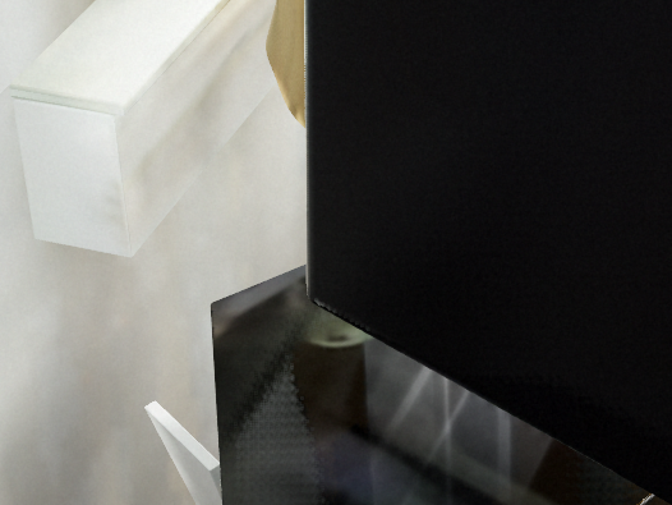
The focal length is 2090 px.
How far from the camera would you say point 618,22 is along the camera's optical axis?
1233 millimetres

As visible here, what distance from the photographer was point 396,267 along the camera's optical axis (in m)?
1.473

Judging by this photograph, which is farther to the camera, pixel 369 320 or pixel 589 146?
pixel 369 320

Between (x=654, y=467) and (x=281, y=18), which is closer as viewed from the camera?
(x=654, y=467)

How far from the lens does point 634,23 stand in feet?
4.020

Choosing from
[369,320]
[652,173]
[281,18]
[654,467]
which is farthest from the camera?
[281,18]

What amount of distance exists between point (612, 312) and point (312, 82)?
0.909 ft

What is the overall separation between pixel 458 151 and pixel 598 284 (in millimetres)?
131

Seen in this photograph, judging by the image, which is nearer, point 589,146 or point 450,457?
point 589,146

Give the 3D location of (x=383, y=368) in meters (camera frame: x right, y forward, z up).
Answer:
(0.038, 1.668, -0.093)

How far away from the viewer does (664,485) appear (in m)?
1.363

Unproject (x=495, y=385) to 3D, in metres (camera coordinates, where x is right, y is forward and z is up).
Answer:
(0.110, 1.447, -0.092)

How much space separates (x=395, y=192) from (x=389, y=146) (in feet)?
0.113

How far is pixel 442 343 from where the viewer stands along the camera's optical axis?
1.469m

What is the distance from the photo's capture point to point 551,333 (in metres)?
1.384

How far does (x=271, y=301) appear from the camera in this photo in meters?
1.752

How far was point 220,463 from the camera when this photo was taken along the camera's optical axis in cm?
158.1

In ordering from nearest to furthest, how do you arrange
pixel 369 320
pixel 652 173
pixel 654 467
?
pixel 652 173 < pixel 654 467 < pixel 369 320

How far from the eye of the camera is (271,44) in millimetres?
1734

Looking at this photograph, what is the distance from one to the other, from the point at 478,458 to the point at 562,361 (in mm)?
208

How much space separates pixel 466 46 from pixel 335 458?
387mm

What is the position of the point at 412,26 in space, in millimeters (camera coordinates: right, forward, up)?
(49, 1362, 147)

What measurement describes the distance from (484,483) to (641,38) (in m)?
0.442
